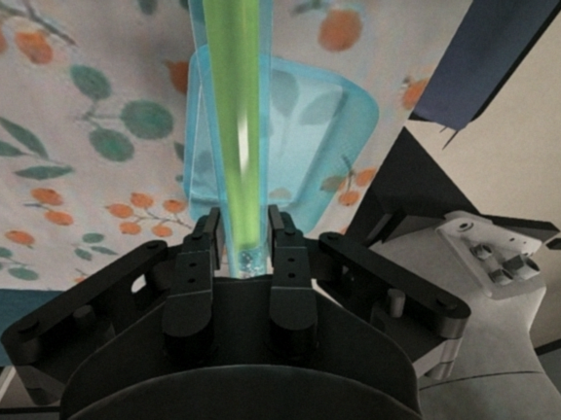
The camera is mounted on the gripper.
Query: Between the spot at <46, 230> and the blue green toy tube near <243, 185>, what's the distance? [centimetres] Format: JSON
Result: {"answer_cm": 27.0}
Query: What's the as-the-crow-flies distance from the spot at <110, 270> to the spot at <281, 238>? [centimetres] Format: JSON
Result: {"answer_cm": 6.9}
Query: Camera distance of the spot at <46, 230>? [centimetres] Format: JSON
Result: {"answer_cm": 25.8}
